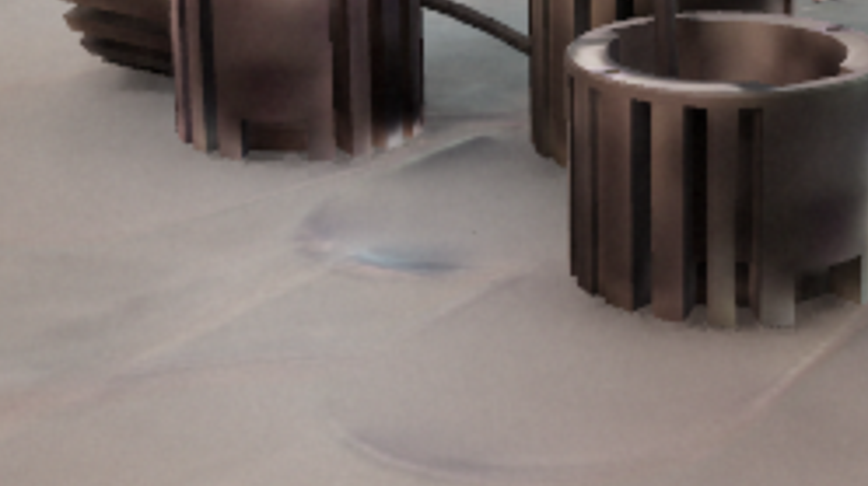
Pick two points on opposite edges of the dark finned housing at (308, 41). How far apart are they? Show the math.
Real span ≈ 4.9 cm
Edge pixels: (171, 45), (422, 38)
Span in pixels = √((422 - 171)² + (45 - 38)²) = 251 px
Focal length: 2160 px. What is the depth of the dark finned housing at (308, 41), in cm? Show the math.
Distance from the camera = focal length × real span / span in pixels = 2160 × 4.9 / 251 = 42.2 cm
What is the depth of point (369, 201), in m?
0.394
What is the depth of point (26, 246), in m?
0.377
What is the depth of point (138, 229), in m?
0.384
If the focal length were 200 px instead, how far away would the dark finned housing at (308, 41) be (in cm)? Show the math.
Distance from the camera = focal length × real span / span in pixels = 200 × 4.9 / 251 = 3.9 cm
